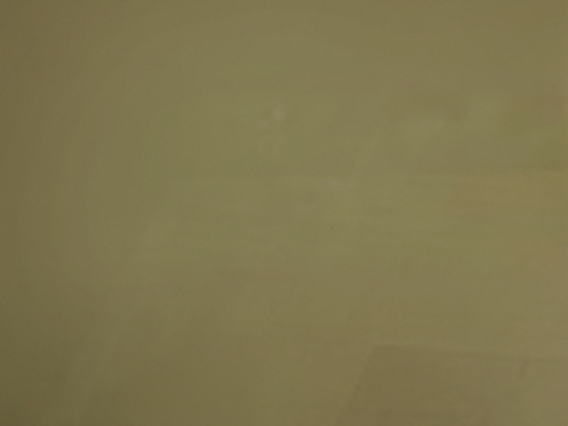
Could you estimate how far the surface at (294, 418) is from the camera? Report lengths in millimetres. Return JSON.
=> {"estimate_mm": 104}
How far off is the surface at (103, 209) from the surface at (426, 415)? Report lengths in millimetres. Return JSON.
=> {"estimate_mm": 36}
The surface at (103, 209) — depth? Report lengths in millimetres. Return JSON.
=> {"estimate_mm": 113}
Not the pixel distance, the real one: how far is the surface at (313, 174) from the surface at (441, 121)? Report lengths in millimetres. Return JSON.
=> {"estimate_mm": 14}
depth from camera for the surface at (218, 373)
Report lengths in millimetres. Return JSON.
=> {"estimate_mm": 106}
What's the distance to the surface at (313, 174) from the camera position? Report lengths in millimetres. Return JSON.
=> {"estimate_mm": 114}
